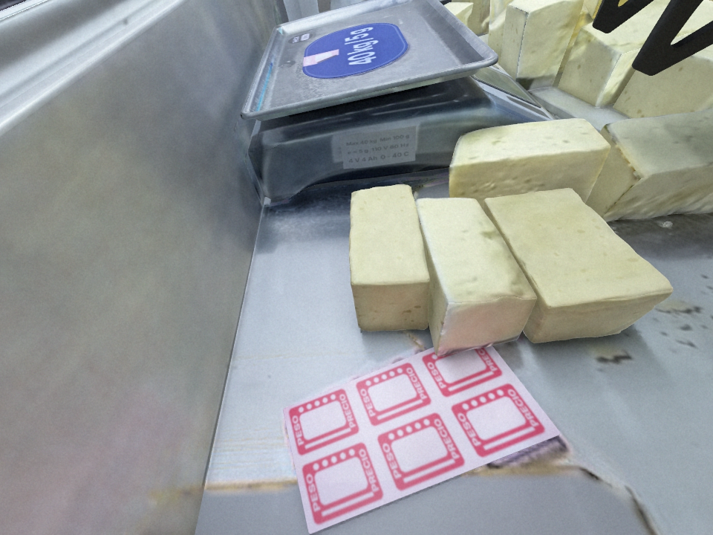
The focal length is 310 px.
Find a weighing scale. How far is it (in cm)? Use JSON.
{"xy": [353, 41], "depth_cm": 42.4}
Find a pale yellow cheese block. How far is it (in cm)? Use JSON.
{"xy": [568, 270], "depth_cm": 20.3}
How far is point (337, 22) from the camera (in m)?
0.507
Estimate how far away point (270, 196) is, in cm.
38.8
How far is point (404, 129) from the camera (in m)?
0.328
